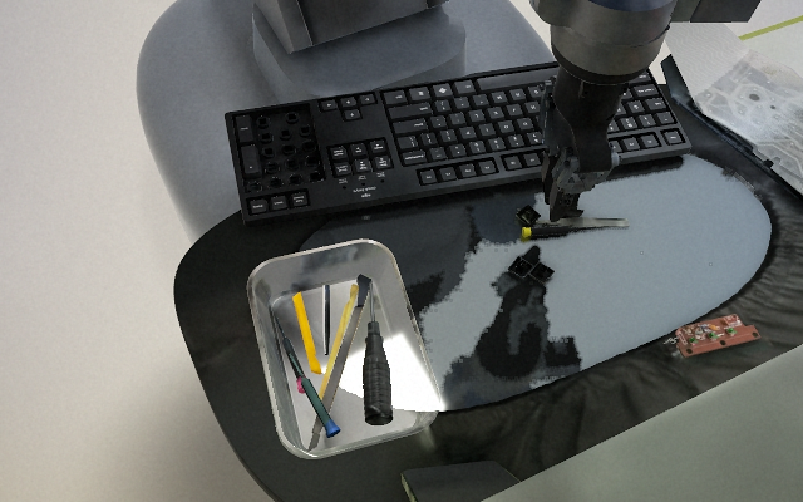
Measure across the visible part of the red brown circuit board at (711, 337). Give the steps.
Actual span ≈ 2.6 cm
Opposite edges: (707, 320), (714, 350)
Apparent span = √((714 − 707)² + (350 − 320)²) = 31 px
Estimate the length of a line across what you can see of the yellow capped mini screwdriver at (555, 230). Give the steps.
Actual span ≈ 6.7 cm
Opposite edges: (522, 232), (593, 229)
Apparent span = √((593 − 522)² + (232 − 229)²) = 71 px
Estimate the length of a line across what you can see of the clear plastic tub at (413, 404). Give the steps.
Actual span ≈ 12.0 cm
Opposite edges: (263, 365), (418, 331)
Apparent span = √((418 − 263)² + (365 − 331)²) = 159 px
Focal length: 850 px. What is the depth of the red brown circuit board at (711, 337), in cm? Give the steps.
Distance = focal length × actual span ÷ apparent span = 850 × 2.6 ÷ 31 = 71.3 cm
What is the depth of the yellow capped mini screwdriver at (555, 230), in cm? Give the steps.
Distance = focal length × actual span ÷ apparent span = 850 × 6.7 ÷ 71 = 80.2 cm
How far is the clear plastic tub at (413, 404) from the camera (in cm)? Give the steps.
Distance = focal length × actual span ÷ apparent span = 850 × 12.0 ÷ 159 = 64.2 cm
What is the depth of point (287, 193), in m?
0.76
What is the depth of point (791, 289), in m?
0.73
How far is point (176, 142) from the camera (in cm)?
105.6
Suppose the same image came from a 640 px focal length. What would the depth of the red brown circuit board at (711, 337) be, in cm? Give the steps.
Distance = focal length × actual span ÷ apparent span = 640 × 2.6 ÷ 31 = 53.7 cm
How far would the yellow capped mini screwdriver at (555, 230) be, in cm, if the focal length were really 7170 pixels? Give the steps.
Distance = focal length × actual span ÷ apparent span = 7170 × 6.7 ÷ 71 = 676.6 cm
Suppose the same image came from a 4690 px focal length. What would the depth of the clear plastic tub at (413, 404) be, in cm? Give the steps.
Distance = focal length × actual span ÷ apparent span = 4690 × 12.0 ÷ 159 = 354.0 cm
